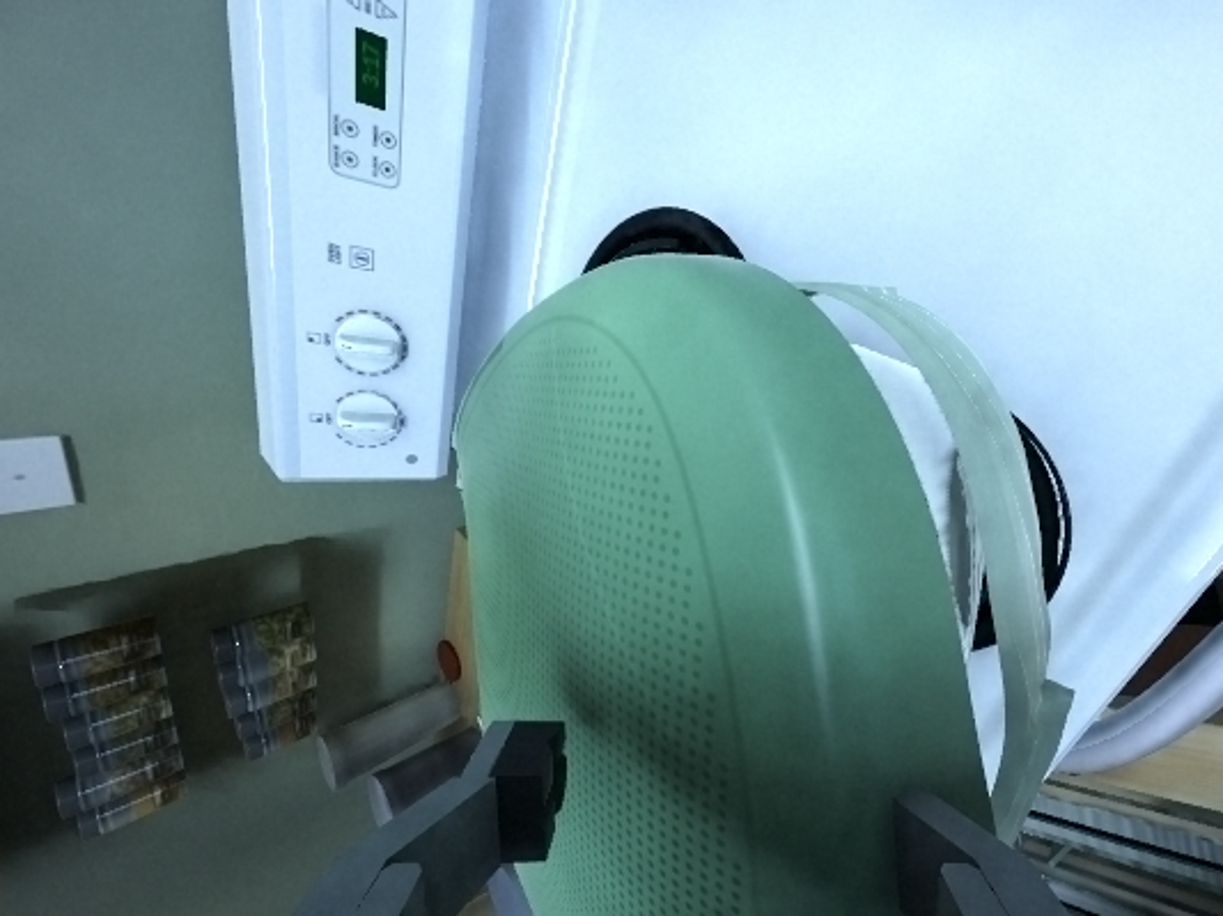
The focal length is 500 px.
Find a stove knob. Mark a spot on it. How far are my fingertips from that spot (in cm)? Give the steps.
Where the fingertips would meet: pixel (681, 743), depth ≈ 10.9 cm
Stove knob: pixel (370, 331), depth ≈ 42.5 cm
Forward = object depth - fingertip depth = 42.5 - 10.9 = 31.6 cm
Right of the fingertips ≈ -26.3 cm
Down from the fingertips ≈ -16.8 cm
Distance = sqrt(forward^2 + right^2 + down^2) = sqrt(31.6^2 + (-26.3)^2 + (-16.8)^2) = 44.4 cm
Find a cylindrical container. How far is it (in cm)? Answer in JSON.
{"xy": [370, 749], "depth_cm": 76.9}
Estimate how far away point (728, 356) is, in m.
0.088
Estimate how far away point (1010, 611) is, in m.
0.151
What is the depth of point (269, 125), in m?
0.347
